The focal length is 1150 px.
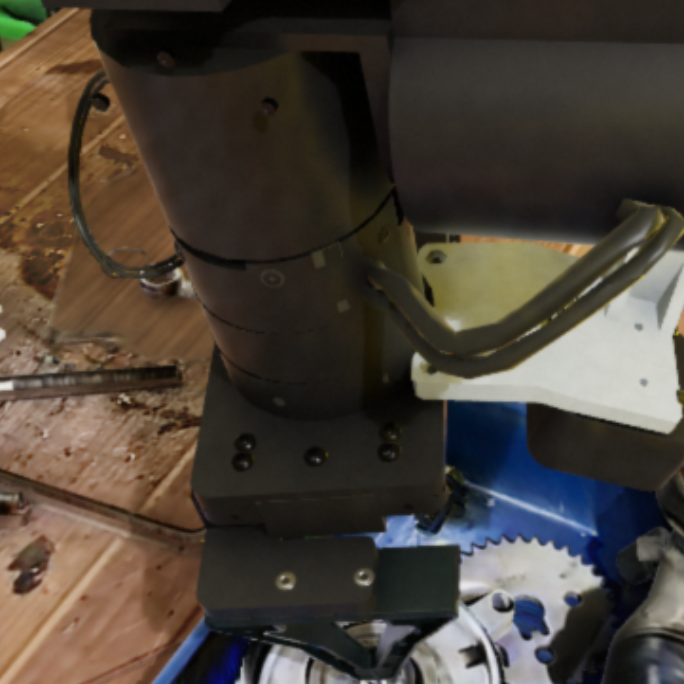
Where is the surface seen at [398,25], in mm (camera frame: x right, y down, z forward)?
(11, -58, 220)

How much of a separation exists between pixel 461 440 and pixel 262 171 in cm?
25.3

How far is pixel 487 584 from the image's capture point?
0.435 m

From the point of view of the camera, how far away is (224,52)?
0.231 meters

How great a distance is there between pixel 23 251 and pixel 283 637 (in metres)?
0.341

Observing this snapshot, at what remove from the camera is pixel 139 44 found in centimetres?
23.8

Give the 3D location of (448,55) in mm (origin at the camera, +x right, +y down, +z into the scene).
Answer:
(20, -52, 218)

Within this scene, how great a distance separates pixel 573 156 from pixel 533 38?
0.022 m

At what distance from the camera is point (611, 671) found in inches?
15.05

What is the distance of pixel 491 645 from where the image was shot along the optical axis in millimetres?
381

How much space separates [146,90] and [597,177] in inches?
3.50

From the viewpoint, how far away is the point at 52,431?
1.657 ft

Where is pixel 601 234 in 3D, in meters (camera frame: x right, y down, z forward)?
(0.051, -0.021, 0.227)

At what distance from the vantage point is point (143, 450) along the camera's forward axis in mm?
496

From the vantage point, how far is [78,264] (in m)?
0.589

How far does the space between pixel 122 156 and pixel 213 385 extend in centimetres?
36.9

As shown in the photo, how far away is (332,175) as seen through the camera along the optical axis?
0.249 m
